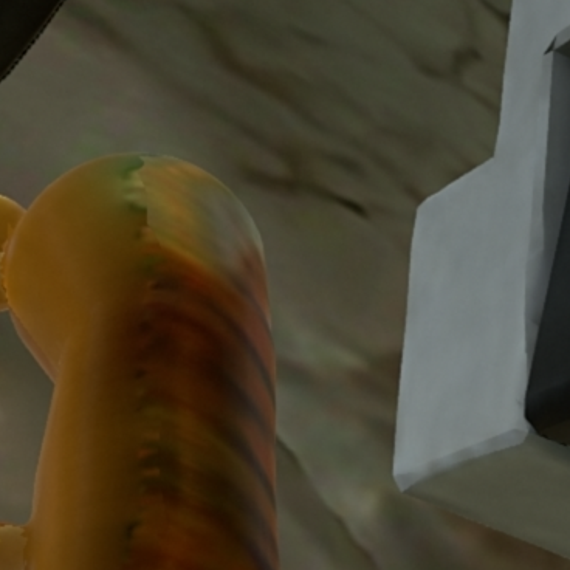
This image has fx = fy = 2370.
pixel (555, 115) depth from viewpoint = 175 millimeters.
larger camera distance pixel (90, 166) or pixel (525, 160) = Pixel (90, 166).
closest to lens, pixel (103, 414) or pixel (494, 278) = Pixel (494, 278).
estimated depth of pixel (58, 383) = 306 millimeters.
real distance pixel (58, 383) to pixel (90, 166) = 35 millimeters.
